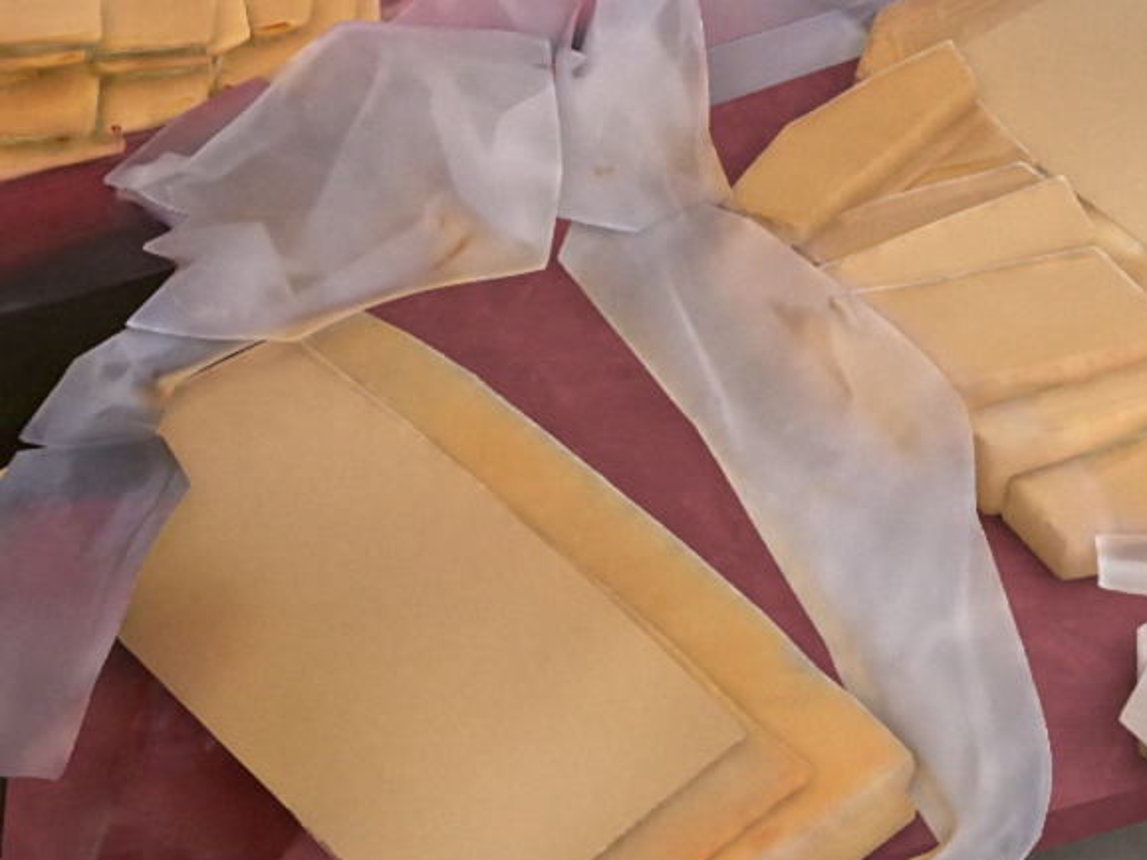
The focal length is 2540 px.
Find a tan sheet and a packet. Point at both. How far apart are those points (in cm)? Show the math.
Tan sheet: pixel (288, 610), depth ≈ 188.0 cm
Packet: pixel (985, 310), depth ≈ 199.0 cm
Offset in the image plane ≈ 57.9 cm
Depth offset = 199.0 - 188.0 = 11.0 cm
Total distance = √(offset in the image plane² + depth offset²) = √(57.9² + 11.0²) = 58.9 cm
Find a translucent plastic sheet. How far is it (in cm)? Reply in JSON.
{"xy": [848, 449], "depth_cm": 190.7}
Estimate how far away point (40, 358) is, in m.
3.00
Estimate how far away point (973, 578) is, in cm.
172.8
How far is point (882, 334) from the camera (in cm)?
195.4
